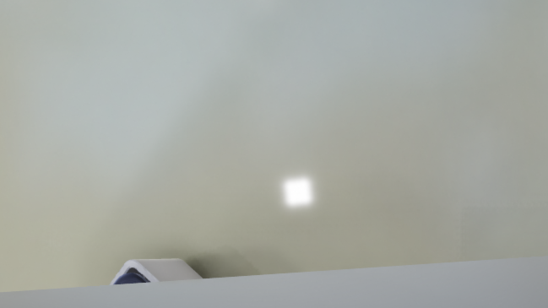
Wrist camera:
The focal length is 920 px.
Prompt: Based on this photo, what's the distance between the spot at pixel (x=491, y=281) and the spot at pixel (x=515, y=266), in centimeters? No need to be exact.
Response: 1 centimeter

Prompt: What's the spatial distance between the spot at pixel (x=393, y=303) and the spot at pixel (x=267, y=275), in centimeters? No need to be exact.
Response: 2 centimeters

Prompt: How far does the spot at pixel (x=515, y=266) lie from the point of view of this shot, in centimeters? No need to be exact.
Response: 9 centimeters

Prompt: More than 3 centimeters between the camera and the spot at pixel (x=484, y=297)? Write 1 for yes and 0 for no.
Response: 1

